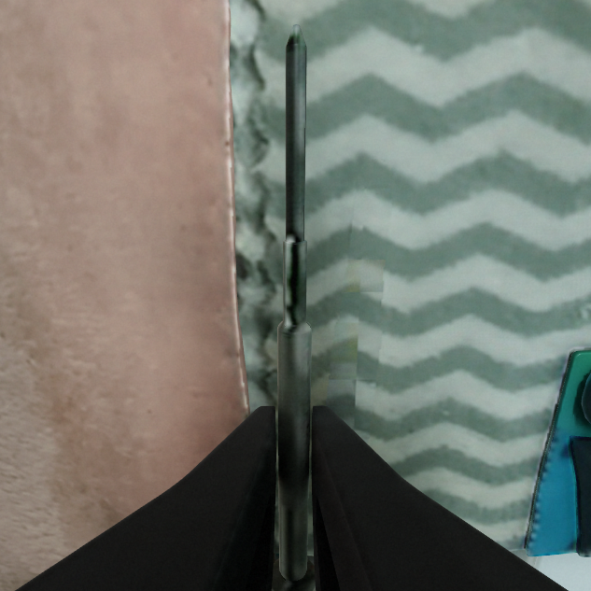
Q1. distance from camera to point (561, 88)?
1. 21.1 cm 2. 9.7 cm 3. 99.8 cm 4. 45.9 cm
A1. 2. 9.7 cm

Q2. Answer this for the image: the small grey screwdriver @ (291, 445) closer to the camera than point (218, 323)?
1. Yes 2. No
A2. 1. Yes

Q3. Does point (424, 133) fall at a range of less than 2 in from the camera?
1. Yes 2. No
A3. 2. No

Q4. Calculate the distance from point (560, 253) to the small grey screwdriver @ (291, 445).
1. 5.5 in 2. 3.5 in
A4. 2. 3.5 in

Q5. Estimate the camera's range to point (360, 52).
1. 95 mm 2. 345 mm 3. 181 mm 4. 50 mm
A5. 1. 95 mm

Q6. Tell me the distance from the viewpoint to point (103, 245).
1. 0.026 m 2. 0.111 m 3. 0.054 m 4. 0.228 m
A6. 2. 0.111 m

